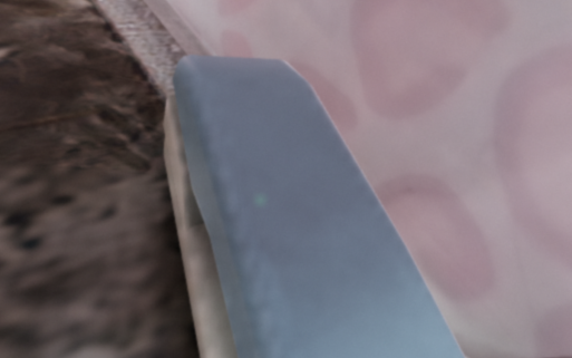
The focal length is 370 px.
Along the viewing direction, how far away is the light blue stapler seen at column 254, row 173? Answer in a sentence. The light blue stapler seen at column 254, row 173 lies at roughly 6.7 centimetres from the camera.
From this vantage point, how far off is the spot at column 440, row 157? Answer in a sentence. In this image, the depth of the spot at column 440, row 157 is roughly 12.8 centimetres.
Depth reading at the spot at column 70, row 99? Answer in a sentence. The distance from the camera to the spot at column 70, row 99 is 11.7 centimetres.
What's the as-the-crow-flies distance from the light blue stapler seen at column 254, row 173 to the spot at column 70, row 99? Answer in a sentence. From the light blue stapler seen at column 254, row 173 to the spot at column 70, row 99 it is 7.4 centimetres.
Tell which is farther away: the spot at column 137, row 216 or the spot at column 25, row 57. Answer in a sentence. Of the pair the spot at column 137, row 216 and the spot at column 25, row 57, the one farther out is the spot at column 25, row 57.
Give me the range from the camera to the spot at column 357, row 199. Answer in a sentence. The camera sees the spot at column 357, row 199 at a depth of 6.7 centimetres.
